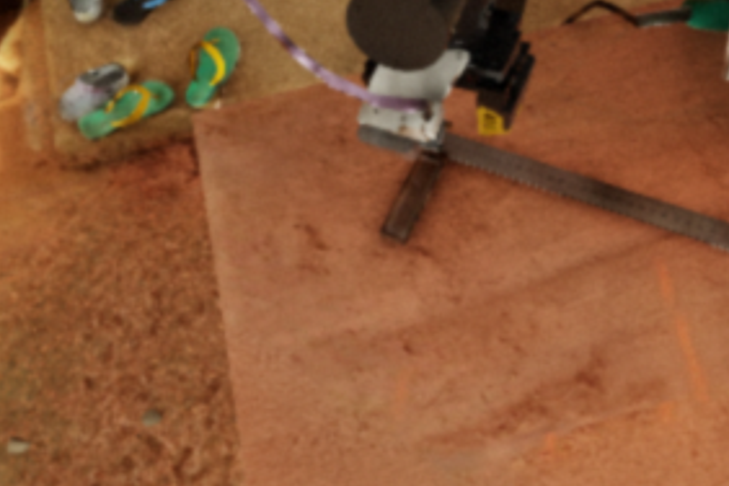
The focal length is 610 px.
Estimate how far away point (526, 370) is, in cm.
47.1
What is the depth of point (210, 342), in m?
1.266
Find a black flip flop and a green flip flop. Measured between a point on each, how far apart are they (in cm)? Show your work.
Black flip flop: at (133, 9), depth ≈ 156.8 cm
Green flip flop: at (109, 115), depth ≈ 145.8 cm
Offset across the image ≈ 29.6 cm
Depth offset = 156.8 - 145.8 = 11.0 cm
Straight-line distance = √(offset across the image² + depth offset²) = √(29.6² + 11.0²) = 31.6 cm
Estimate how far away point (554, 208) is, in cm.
54.6
